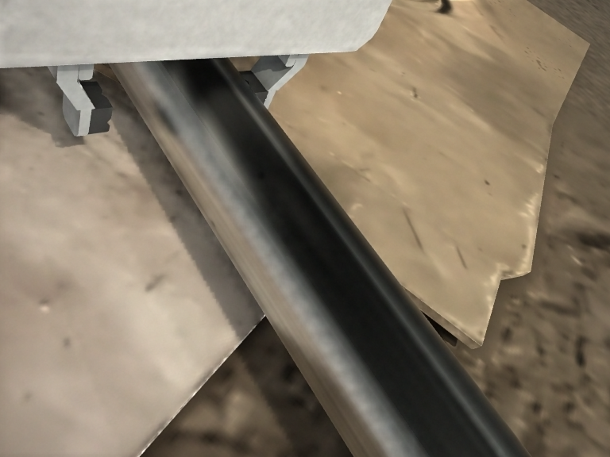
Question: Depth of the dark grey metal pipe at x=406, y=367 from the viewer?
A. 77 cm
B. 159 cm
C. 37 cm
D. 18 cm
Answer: D

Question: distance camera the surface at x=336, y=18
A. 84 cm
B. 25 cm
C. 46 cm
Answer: B

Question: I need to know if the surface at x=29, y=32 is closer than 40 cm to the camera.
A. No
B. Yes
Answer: B

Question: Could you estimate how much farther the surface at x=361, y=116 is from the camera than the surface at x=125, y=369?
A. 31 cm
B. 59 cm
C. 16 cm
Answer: C

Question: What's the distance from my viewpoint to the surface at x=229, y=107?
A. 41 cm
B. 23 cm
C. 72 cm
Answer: B

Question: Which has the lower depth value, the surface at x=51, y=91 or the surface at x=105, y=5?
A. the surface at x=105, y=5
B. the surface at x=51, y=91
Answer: A

